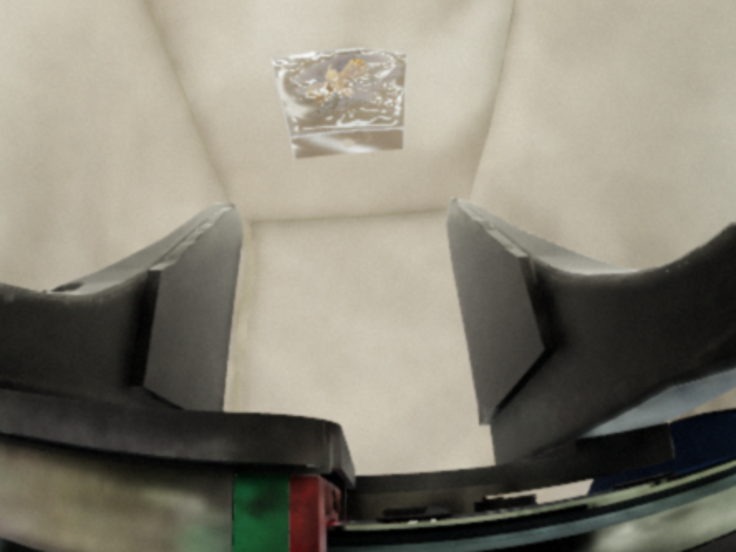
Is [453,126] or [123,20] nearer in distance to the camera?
[123,20]

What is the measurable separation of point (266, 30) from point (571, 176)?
5.15 inches

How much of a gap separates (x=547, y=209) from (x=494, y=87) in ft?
0.223

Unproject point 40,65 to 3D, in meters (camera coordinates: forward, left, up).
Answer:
(0.115, 0.102, 0.064)

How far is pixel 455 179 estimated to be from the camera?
0.266m

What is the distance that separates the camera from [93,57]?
13.6 cm

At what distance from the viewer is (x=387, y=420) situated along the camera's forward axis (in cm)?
22.6

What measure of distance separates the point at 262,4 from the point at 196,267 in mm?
116

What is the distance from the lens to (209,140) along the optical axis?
0.738 ft

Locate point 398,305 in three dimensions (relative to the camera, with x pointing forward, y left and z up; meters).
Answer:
(0.274, -0.018, -0.017)

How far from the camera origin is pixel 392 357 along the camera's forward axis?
258 millimetres

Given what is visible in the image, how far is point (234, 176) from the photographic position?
25.2 centimetres

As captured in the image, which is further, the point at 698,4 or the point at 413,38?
the point at 413,38

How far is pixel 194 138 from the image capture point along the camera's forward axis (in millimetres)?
217

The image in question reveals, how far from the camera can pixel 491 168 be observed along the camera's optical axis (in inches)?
8.15

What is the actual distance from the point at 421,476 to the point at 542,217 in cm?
13.7

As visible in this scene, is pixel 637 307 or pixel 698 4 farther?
pixel 698 4
